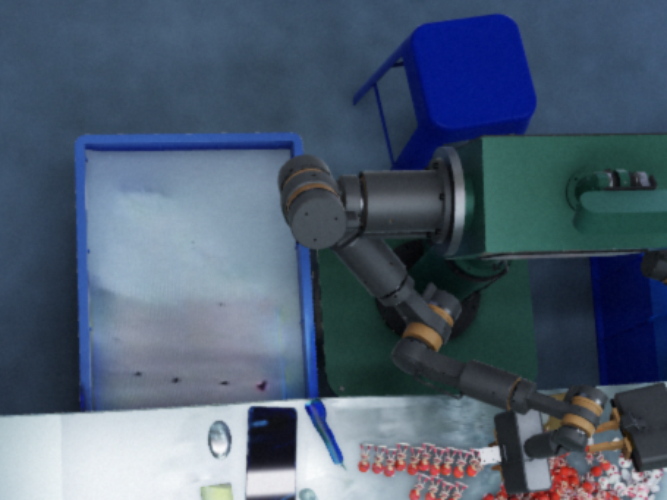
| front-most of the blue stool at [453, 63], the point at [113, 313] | point at [113, 313] |
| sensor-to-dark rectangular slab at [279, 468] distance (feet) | 6.5 |
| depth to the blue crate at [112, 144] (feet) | 7.5 |
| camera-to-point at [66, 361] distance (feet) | 8.9 |
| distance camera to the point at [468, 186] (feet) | 5.6 |
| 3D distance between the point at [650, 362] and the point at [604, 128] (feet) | 2.4 |
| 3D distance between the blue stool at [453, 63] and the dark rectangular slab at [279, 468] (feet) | 3.5 |
